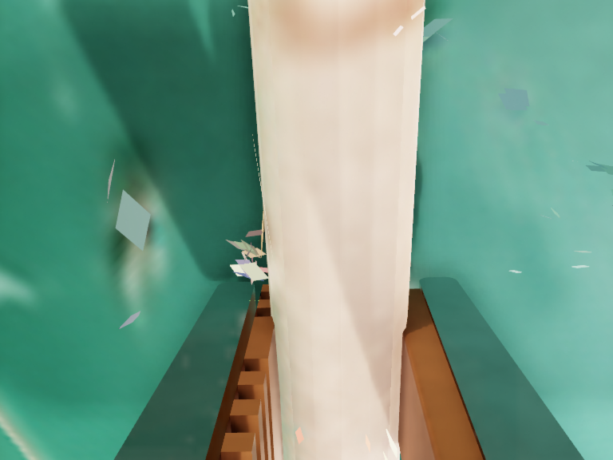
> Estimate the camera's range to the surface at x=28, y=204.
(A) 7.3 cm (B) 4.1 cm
(A)
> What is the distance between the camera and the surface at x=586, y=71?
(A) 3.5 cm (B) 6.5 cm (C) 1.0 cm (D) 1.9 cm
(B)
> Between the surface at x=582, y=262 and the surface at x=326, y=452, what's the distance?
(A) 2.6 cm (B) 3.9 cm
(B)
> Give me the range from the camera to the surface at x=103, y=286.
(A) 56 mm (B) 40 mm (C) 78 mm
(C)
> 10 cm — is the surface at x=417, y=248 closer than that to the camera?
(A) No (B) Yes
(B)
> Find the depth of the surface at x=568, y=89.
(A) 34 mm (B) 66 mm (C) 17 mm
(B)
